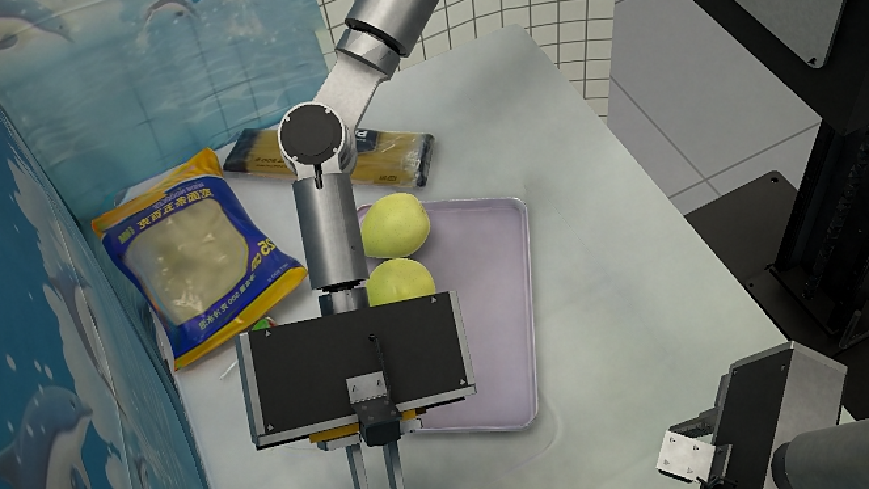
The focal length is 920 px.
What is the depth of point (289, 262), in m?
1.06
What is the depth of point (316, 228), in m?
0.67
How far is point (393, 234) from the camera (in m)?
1.05
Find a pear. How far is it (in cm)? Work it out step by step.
Location: (400, 214)
Opposite edges: (362, 225), (429, 225)
Size in pixels = 429 - 362 = 67 px
Actual size: about 7.9 cm
Depth = focal length * actual size / size in pixels = 920 * 7.9 / 67 = 108.5 cm
